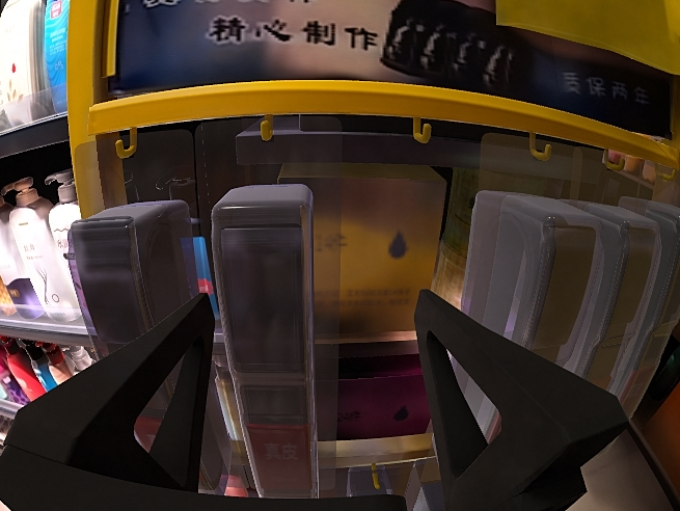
the surface at [366, 256]/the hanging packaged product seen at [241, 196] farther from lens = the surface at [366, 256]
sensor-to-yellow display rack seen at [89, 99] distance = 159 mm
measured depth of the surface at [492, 456] = 63 mm
further back: the surface at [678, 425] or the surface at [130, 478] = the surface at [678, 425]
the surface at [492, 358] z distance from camera = 68 mm
